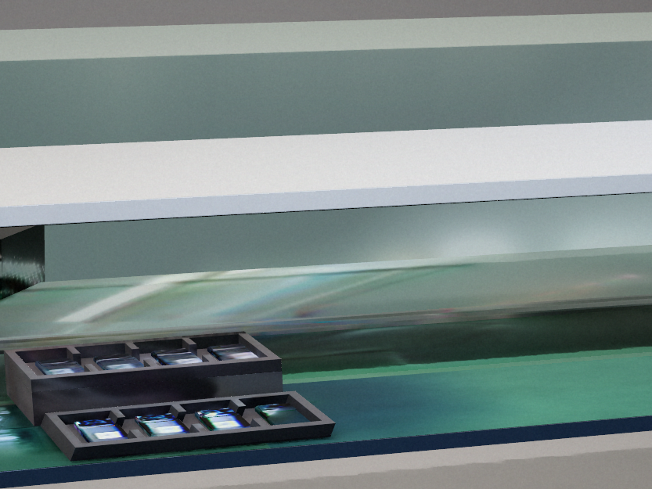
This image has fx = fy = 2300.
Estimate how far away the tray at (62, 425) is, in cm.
423.1
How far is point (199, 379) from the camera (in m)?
4.314
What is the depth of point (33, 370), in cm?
434.8
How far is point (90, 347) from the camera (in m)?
4.436
